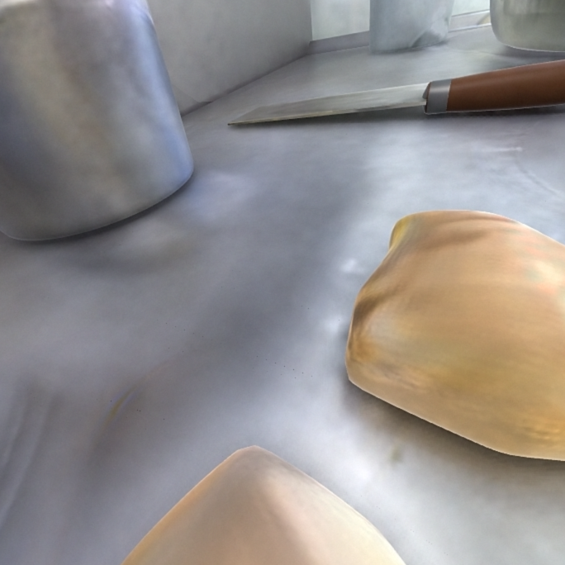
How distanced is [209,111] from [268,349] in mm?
417

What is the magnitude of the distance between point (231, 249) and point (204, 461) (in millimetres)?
91

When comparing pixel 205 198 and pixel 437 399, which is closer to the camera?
pixel 437 399

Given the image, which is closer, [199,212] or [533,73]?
[199,212]

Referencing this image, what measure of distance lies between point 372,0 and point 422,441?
73.5cm

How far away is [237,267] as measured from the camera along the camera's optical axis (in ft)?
0.42

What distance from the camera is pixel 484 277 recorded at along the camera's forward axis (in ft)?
0.18

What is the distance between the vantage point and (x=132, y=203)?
6.92 inches

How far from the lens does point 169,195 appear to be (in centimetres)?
19.5

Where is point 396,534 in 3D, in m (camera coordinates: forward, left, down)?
(0.057, -0.022, 0.049)

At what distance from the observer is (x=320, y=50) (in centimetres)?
74.5

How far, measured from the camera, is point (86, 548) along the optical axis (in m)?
0.06

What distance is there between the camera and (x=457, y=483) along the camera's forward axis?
62 millimetres

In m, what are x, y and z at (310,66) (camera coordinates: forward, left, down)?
(0.583, -0.055, -0.430)

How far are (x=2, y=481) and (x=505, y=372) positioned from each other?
118 millimetres

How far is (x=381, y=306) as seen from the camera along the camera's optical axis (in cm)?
6.3

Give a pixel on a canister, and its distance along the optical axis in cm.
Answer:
(396, 15), 51.5 cm

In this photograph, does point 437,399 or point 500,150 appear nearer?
point 437,399
